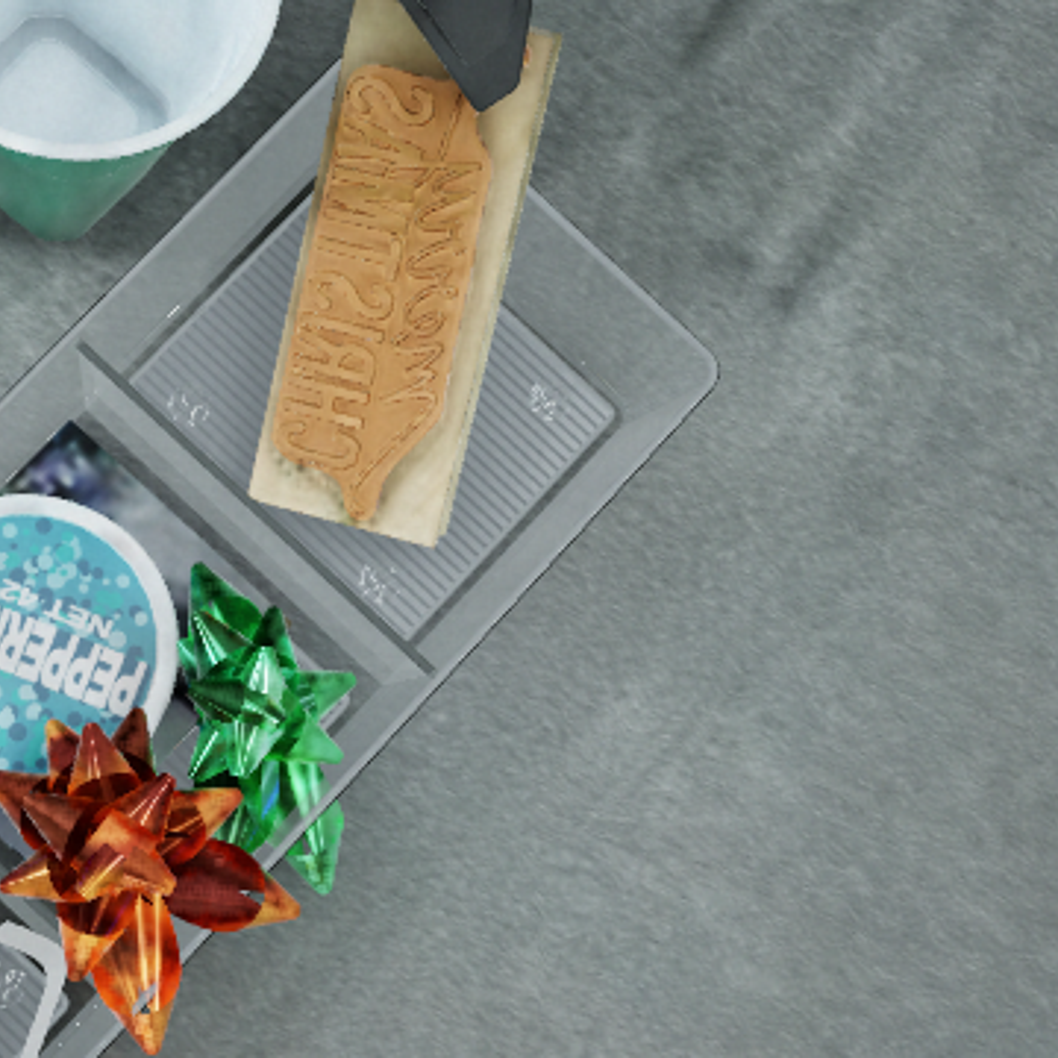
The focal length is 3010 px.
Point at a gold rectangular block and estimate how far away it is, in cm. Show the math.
Position in the image: (389, 333)
Edges: (302, 244), (502, 291)
Size in pixels = √((502 - 302)² + (291 - 244)²) = 205 px
Physical size ≈ 5.3 cm
Depth = focal length × physical size / size in pixels = 3010 × 5.3 / 205 = 77.8 cm
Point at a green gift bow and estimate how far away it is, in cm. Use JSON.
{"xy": [271, 753], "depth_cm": 76.5}
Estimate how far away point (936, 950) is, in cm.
81.3
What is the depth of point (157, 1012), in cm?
71.6
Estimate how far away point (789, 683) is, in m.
0.822
